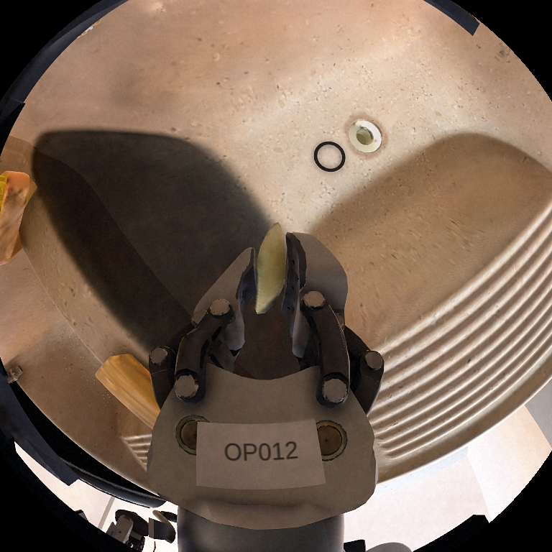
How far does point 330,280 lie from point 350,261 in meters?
0.27

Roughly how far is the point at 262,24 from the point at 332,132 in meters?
0.20

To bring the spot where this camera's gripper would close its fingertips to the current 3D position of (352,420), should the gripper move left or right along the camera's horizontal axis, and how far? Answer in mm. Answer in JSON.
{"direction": "right", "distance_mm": 27}

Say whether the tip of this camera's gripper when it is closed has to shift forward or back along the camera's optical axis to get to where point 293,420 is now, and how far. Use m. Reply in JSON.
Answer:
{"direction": "back", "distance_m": 0.074}

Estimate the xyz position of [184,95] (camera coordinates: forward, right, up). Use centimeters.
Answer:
(17.1, -9.7, 19.1)

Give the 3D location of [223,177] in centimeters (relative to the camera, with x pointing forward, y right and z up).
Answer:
(28.5, -7.2, 13.7)

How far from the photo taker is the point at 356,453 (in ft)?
0.16

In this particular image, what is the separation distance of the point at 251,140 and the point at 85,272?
0.29 metres

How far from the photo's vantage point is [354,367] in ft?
0.26

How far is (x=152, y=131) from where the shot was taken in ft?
0.59

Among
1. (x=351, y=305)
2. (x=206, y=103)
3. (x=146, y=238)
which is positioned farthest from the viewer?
(x=351, y=305)

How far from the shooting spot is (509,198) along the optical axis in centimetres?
19.1

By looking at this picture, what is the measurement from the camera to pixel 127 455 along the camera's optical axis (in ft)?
1.33

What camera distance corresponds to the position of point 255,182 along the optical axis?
1.017ft

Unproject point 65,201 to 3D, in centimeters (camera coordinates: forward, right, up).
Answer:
(10.4, -15.1, 5.3)

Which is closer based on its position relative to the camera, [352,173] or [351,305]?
[351,305]

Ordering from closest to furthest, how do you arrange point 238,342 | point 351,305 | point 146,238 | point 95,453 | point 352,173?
point 238,342
point 146,238
point 351,305
point 352,173
point 95,453

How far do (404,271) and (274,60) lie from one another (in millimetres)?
319

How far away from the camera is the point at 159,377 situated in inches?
2.75

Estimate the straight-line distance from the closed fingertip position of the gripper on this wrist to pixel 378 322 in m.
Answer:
0.18

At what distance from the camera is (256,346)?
20.6cm

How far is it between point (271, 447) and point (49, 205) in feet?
0.62

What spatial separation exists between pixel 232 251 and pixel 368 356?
0.20 metres

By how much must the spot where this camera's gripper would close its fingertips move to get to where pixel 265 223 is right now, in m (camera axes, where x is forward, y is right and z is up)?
(0.181, -0.011, 0.061)

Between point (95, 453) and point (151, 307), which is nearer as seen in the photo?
point (151, 307)

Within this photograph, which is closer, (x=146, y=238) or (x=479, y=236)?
(x=146, y=238)

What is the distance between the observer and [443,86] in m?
0.21
